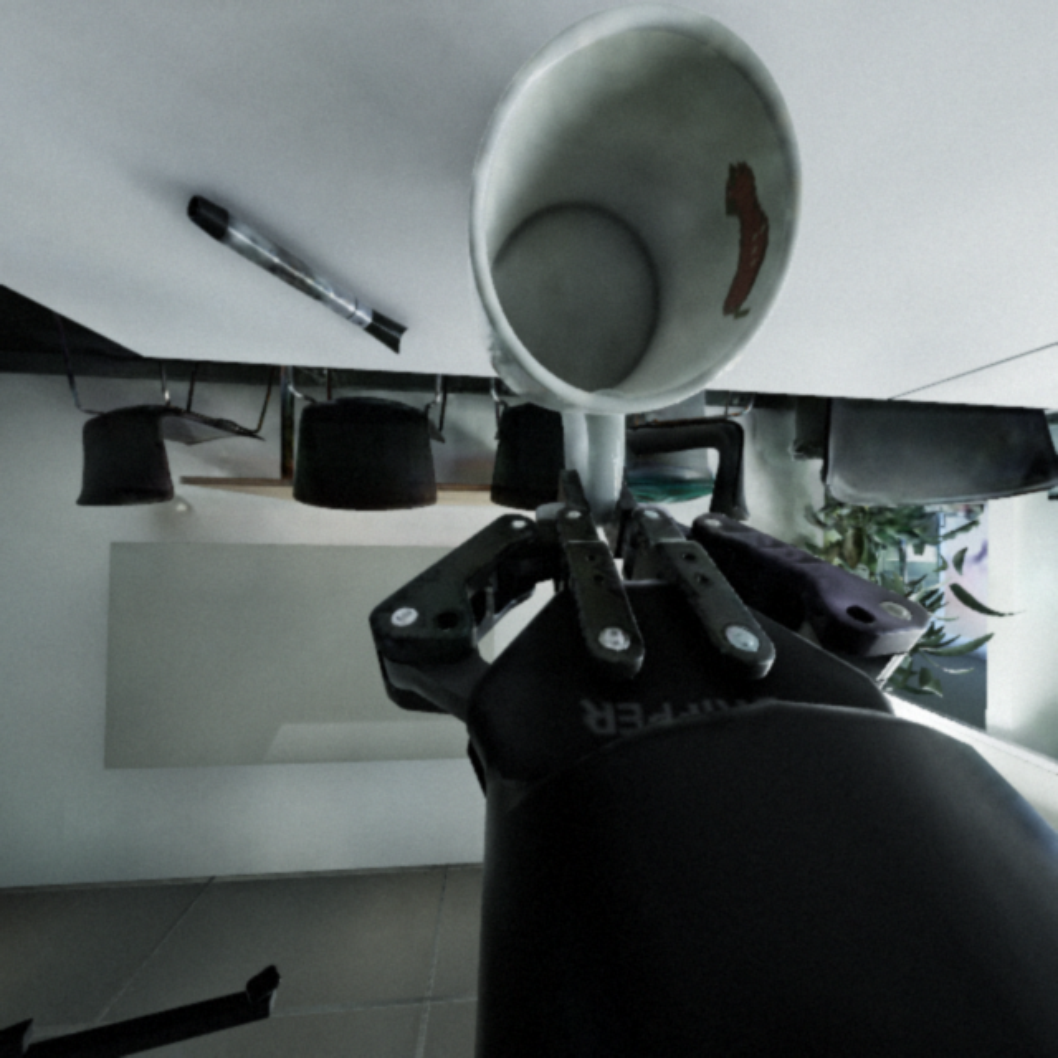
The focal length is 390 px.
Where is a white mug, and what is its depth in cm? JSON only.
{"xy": [653, 227], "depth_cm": 16.7}
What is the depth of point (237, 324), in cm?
29.8
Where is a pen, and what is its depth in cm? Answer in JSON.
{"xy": [233, 237], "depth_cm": 19.0}
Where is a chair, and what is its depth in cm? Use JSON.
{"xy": [141, 470], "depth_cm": 136.0}
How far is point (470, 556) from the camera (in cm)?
10.6
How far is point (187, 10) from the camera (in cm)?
11.7
